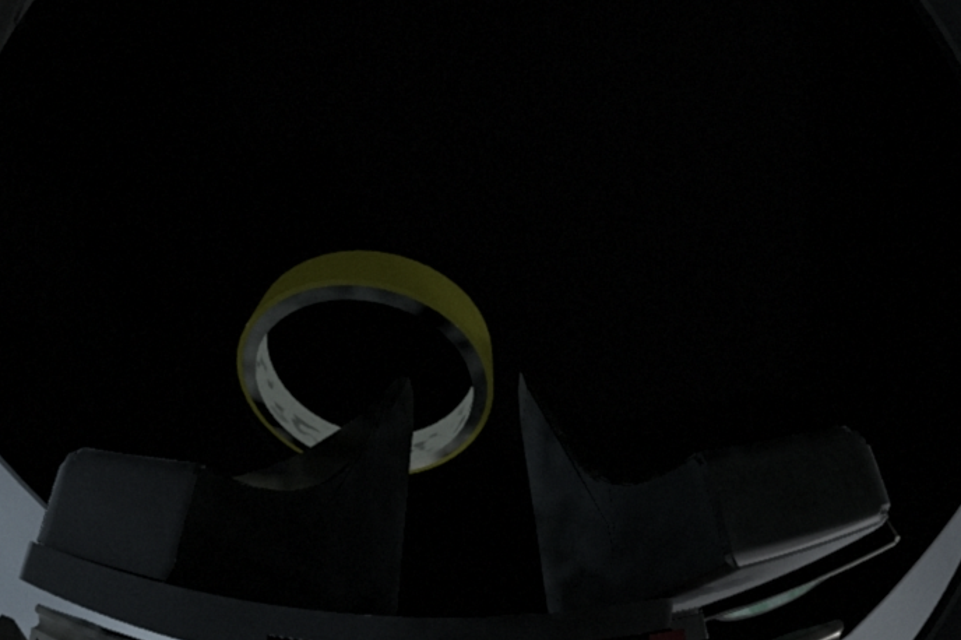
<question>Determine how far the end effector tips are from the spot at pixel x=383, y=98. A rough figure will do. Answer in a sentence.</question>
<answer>Measured from the fingertips, the spot at pixel x=383, y=98 is 3 in away.</answer>
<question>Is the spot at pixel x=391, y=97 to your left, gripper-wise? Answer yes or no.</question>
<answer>yes</answer>
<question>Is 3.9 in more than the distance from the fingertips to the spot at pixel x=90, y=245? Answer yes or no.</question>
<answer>no</answer>
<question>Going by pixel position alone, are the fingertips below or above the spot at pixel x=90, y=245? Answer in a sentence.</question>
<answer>The fingertips appear below the spot at pixel x=90, y=245 in the picture.</answer>
